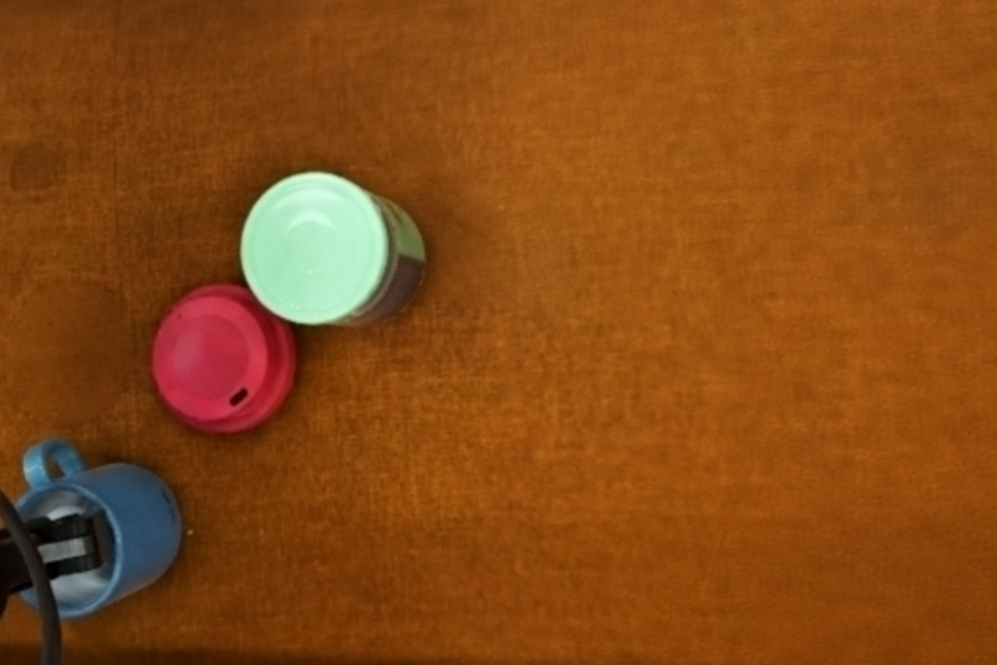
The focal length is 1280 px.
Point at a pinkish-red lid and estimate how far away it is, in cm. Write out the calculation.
Pixel: (235, 378)
Edges: (166, 313), (277, 407)
Size in the image = √((277 − 166)² + (407 − 313)²) = 145 px
Actual size ≈ 9.3 cm
Depth = focal length × actual size / size in the image = 1280 × 9.3 / 145 = 82.1 cm
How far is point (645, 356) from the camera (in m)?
0.769
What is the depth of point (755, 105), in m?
0.765
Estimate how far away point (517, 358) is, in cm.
79.0
